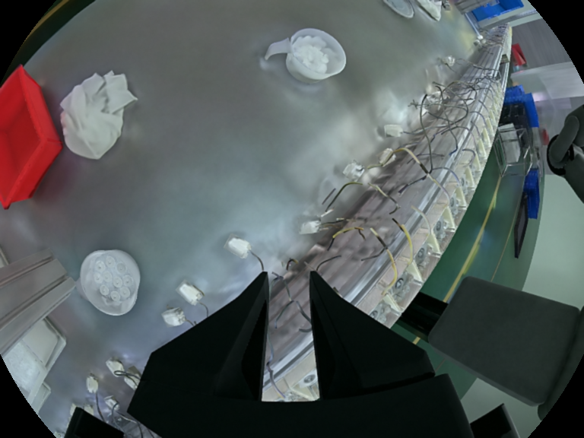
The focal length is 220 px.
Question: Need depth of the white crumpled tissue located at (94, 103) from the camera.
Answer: The white crumpled tissue located at (94, 103) appears at a camera distance of 20.2 centimetres.

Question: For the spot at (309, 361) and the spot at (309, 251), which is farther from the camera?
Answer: Of the two, the spot at (309, 361) and the spot at (309, 251), the farther is the spot at (309, 251).

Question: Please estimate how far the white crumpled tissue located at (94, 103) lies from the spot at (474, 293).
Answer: The distance of the white crumpled tissue located at (94, 103) from the spot at (474, 293) is about 72.1 centimetres.

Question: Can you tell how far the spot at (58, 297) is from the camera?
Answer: In this image, the depth of the spot at (58, 297) is roughly 17.5 centimetres.

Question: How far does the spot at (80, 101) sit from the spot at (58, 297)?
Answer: Taking depth into account, the spot at (58, 297) and the spot at (80, 101) are 28.2 centimetres apart.

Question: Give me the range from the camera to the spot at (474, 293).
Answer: The camera depth at the spot at (474, 293) is 30.7 centimetres.

